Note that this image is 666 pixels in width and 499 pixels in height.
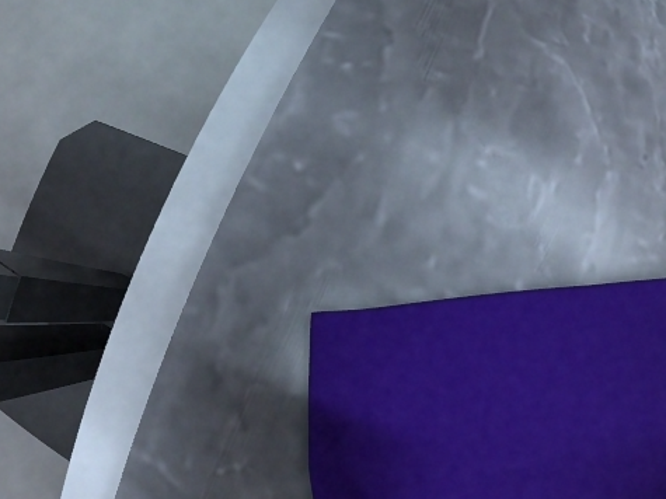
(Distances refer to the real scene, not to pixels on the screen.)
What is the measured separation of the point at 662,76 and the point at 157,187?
720 millimetres

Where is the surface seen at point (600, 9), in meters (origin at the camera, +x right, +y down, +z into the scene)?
(0.160, -0.145, 0.206)

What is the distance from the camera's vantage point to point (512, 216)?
0.190m

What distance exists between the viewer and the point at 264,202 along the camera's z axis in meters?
0.193

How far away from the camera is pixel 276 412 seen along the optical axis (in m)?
0.181

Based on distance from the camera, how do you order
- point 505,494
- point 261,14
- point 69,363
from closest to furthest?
point 505,494
point 69,363
point 261,14

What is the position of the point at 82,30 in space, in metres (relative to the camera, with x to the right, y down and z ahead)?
(-0.741, -0.645, 1.057)

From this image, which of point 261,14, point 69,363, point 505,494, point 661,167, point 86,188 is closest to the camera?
point 505,494

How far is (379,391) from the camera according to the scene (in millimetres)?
175

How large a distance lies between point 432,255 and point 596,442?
0.394ft

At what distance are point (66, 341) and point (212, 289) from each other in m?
0.457

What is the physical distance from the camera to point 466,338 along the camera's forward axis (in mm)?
178

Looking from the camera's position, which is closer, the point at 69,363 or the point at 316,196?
the point at 316,196

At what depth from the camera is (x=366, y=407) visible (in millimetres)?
175

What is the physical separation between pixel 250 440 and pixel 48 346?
1.381 feet

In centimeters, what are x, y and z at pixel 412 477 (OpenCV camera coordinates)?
(3.4, 9.7, 17.1)

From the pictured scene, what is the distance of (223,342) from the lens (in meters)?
0.185

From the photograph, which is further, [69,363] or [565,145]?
[69,363]

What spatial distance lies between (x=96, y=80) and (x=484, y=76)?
1.159 m

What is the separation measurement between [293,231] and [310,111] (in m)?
0.057

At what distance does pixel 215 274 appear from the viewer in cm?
18.9

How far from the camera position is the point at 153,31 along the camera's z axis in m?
1.046
